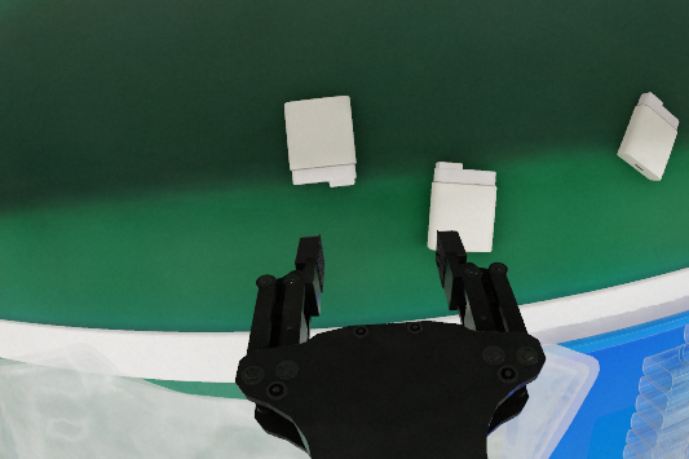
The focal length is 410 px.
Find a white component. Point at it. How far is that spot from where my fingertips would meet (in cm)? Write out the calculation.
Where the fingertips would meet: pixel (379, 246), depth ≈ 17.4 cm
White component: pixel (319, 118), depth ≈ 24.1 cm
Forward = object depth − fingertip depth = 24.1 − 17.4 = 6.7 cm
Right of the fingertips ≈ -3.3 cm
Down from the fingertips ≈ -6.6 cm
Straight-line distance = √(forward² + right² + down²) = √(6.7² + (-3.3)² + (-6.6)²) = 10.0 cm
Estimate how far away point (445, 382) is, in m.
0.102
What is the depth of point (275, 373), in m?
0.107
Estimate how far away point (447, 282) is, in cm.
15.4
